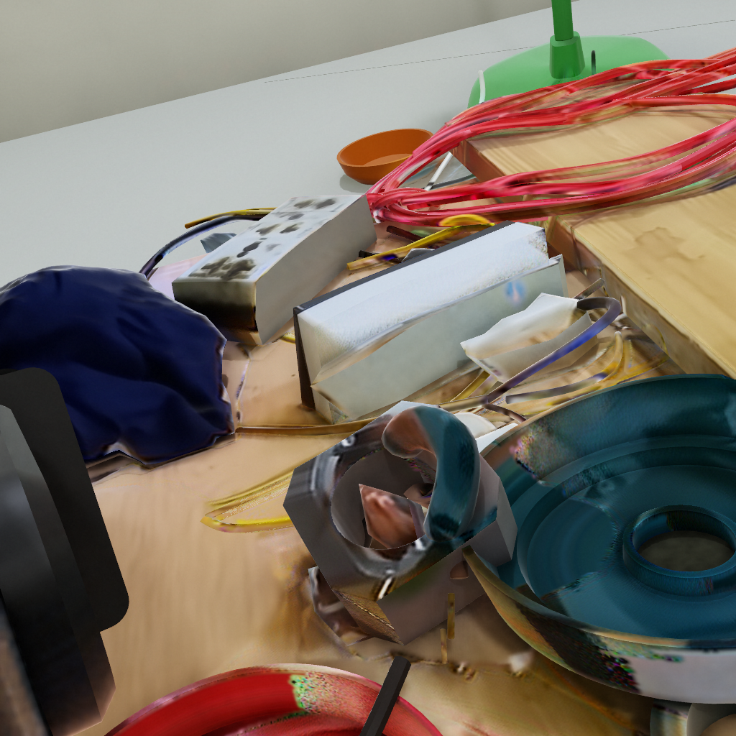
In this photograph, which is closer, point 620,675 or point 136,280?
point 620,675

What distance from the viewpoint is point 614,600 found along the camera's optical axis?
0.715 ft

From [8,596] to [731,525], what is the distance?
0.630 ft

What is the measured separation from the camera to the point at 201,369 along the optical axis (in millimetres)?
359

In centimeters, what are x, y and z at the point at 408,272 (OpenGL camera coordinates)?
(1.7, 3.9, -33.9)

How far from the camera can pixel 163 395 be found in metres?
0.346

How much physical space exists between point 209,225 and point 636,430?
1.135 feet

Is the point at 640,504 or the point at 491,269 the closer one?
the point at 640,504

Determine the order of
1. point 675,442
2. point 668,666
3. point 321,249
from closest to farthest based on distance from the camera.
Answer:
point 668,666
point 675,442
point 321,249

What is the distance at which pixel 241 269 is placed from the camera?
39.8cm

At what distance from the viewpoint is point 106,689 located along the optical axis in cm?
10.8

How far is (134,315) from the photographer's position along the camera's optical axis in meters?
0.365

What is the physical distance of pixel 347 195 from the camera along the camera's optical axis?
458 mm

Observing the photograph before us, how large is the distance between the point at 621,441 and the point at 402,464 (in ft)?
0.242

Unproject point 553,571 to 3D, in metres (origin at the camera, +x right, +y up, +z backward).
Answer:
(0.052, -0.058, -0.233)

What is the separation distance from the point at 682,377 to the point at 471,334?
99mm

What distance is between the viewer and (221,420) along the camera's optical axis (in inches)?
13.44
